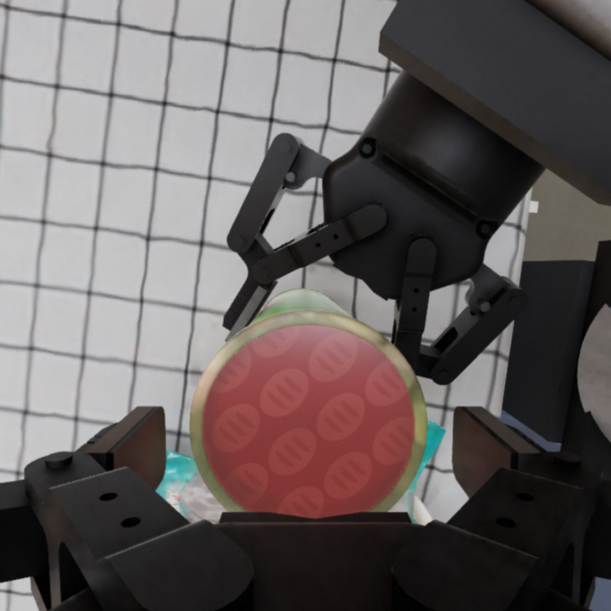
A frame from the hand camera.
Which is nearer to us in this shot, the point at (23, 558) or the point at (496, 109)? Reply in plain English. Looking at the point at (23, 558) and the point at (496, 109), what sits nearer the lens is the point at (23, 558).
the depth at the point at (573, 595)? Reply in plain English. The point at (573, 595) appears at a camera distance of 71 mm.
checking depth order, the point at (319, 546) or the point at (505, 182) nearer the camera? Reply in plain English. Comparing the point at (319, 546) and the point at (505, 182), the smaller distance from the camera belongs to the point at (319, 546).
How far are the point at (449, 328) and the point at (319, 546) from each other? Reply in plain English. From the point at (449, 328) to the point at (319, 546) it is 190 mm.
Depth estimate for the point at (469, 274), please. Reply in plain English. Looking through the camera, the point at (469, 274) is about 213 mm away.
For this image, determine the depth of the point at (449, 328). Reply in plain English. The point at (449, 328) is at a depth of 241 mm.
